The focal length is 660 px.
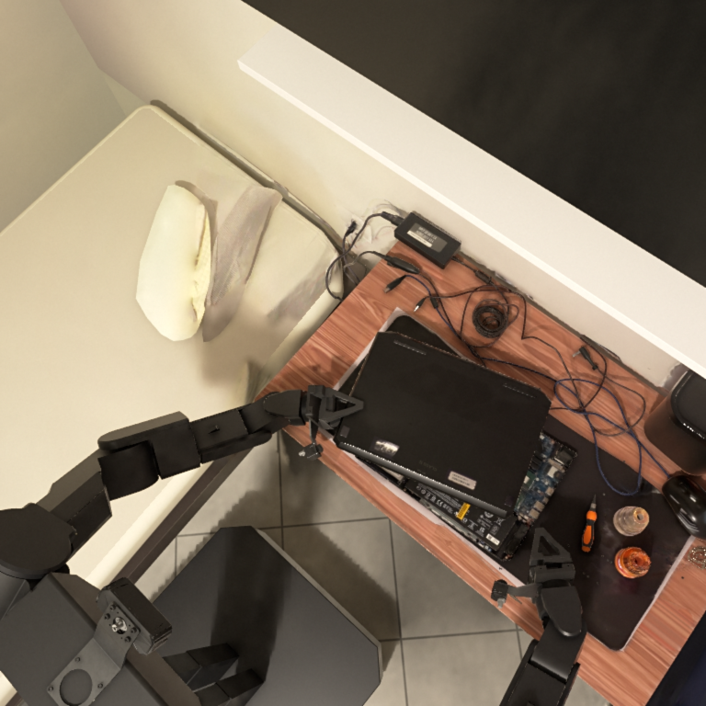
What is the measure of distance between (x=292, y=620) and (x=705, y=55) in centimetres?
168.9

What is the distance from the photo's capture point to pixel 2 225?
252.6 centimetres

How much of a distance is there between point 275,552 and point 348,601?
334mm

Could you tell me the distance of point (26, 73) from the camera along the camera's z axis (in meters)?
2.23

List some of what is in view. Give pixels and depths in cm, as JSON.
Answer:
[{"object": "black laptop back cover", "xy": [464, 456], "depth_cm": 126.7}, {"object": "grey cloth", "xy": [242, 226], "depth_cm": 193.7}, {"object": "orange screwdriver bit holder", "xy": [635, 564], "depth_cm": 119.0}, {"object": "white cushion", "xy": [173, 313], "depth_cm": 178.1}, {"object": "black power brick", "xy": [420, 242], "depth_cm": 150.3}]

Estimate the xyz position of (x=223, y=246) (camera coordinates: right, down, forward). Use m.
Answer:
(-0.373, -0.307, 1.920)

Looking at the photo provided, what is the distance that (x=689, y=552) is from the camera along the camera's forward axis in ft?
4.10

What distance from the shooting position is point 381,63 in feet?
2.33

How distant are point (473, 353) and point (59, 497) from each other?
2.777 feet

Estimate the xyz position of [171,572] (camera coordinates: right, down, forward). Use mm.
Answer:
(-578, 698, 2113)

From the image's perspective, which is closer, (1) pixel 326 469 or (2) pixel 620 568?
(2) pixel 620 568

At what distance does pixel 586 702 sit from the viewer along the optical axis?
1.90 meters

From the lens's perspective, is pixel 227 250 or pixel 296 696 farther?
pixel 227 250

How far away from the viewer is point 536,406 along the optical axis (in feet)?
4.24

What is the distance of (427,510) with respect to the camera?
4.326 ft

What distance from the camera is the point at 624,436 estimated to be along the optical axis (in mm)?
1340

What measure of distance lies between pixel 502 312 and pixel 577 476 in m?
0.38

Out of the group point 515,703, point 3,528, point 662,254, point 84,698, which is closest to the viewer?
point 662,254
